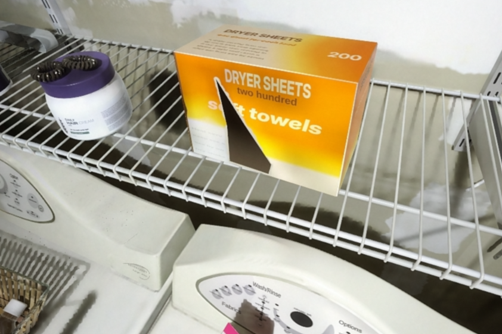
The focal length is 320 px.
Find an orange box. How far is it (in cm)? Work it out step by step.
Pixel: (254, 111)
Edge pixels: (178, 82), (361, 120)
Span in pixels = √((361 - 178)² + (120 - 82)²) = 187 px
True span ≈ 18.5 cm
Distance from the camera = focal length × true span / span in pixels = 320 × 18.5 / 187 = 31.7 cm
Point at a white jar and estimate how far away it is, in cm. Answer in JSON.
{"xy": [116, 103], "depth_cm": 42.0}
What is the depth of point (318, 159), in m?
0.30
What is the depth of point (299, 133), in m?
0.29
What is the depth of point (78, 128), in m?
0.41
